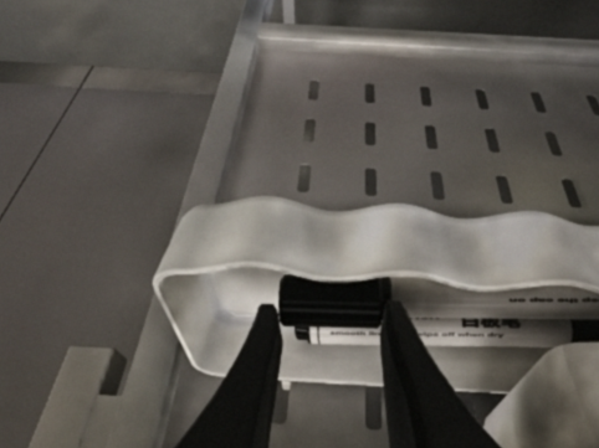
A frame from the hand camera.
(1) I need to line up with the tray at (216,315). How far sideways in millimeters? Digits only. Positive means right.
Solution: -51
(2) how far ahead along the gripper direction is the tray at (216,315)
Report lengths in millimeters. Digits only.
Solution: 42
